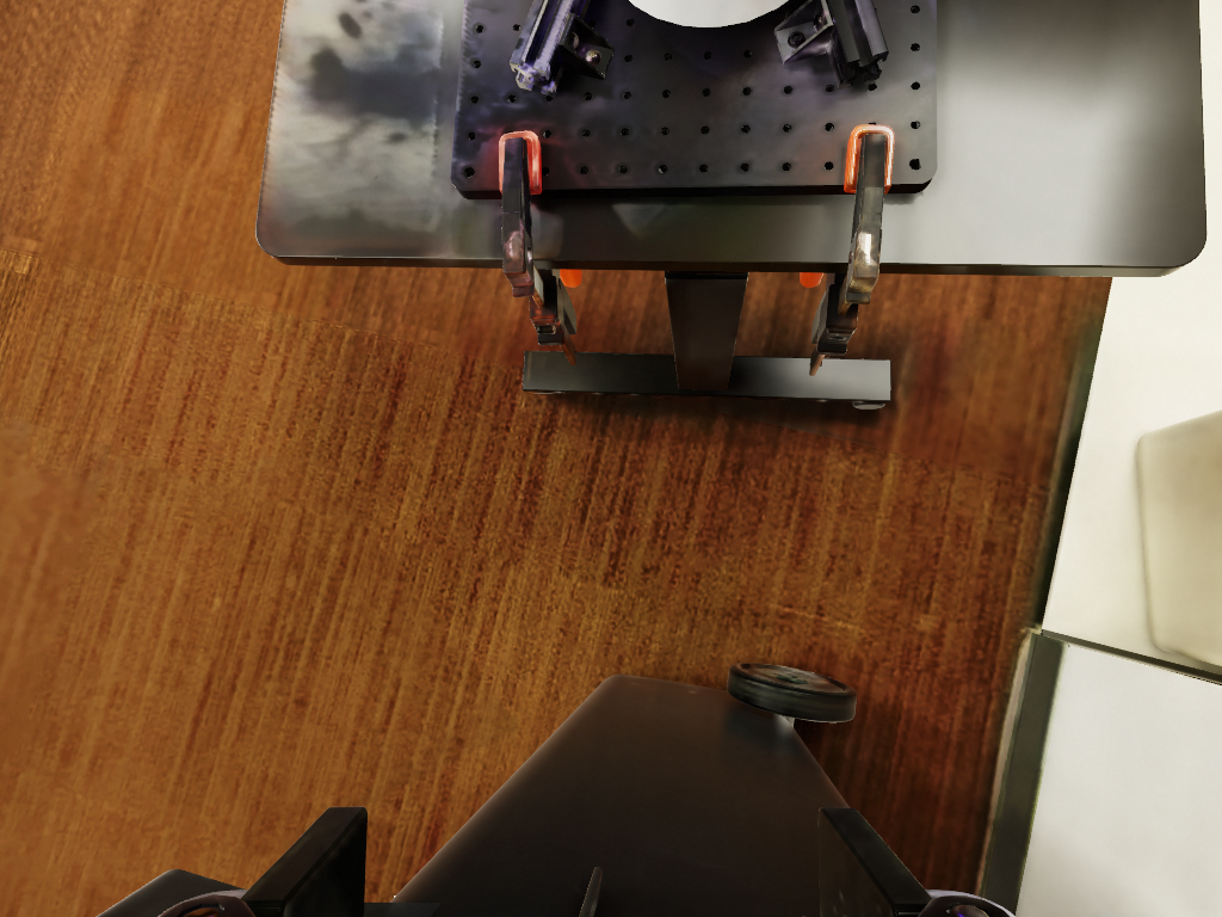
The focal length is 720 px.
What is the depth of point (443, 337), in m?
1.340
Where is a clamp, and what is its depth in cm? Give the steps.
Pixel: (828, 324)
Endpoints: (834, 355), (879, 125)
Span in the image = sqrt((879 - 834)^2 + (355 - 125)^2) = 234 px
Actual span ≈ 15.0 cm
Depth = focal length * actual span / span in the image = 720 * 15.0 / 234 = 46.2 cm
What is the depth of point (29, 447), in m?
1.428
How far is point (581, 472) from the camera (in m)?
1.276
